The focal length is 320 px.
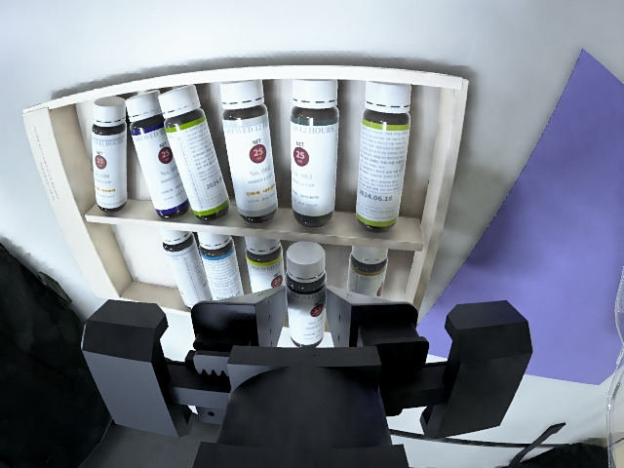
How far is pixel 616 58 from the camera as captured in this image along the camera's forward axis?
0.354 feet

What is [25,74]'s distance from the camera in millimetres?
167

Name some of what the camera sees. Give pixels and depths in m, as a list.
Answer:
- bottle (311, 334): 0.203 m

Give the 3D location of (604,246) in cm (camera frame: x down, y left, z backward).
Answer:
(0.9, -22.2, -17.4)

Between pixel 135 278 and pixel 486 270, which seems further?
pixel 135 278

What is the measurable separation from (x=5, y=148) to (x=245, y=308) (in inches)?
12.41

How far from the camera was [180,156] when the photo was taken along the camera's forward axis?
164 millimetres

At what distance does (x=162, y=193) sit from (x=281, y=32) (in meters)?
0.115

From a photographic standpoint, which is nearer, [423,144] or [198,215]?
[423,144]

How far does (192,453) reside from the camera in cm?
41.2

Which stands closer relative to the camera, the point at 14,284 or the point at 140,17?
the point at 140,17

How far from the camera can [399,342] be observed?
11.0 cm

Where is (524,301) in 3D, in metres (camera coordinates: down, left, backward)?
(0.054, -0.168, -0.215)

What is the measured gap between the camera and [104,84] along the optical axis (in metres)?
0.170

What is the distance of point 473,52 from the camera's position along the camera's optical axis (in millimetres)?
133

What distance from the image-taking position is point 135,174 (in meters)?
0.205

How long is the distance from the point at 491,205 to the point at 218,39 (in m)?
0.187

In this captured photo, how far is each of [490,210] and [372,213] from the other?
0.269 ft
